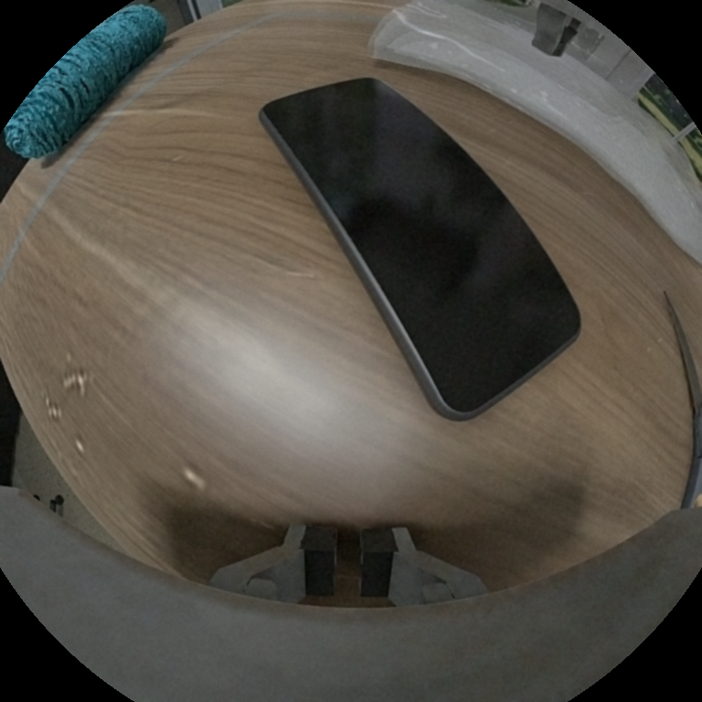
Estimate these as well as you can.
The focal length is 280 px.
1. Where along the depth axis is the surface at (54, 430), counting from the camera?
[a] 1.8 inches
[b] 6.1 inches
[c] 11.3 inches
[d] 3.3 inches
[d] 3.3 inches
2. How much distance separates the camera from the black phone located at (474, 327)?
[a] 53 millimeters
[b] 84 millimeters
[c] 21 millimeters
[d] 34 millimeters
[b] 84 millimeters
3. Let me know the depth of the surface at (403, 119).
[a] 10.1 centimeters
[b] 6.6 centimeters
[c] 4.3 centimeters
[a] 10.1 centimeters
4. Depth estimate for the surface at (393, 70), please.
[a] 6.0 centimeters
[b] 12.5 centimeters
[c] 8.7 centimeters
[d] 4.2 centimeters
[b] 12.5 centimeters
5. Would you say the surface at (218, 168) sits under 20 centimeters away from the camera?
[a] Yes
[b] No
[a] Yes
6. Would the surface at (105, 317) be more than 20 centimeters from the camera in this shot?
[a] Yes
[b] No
[b] No
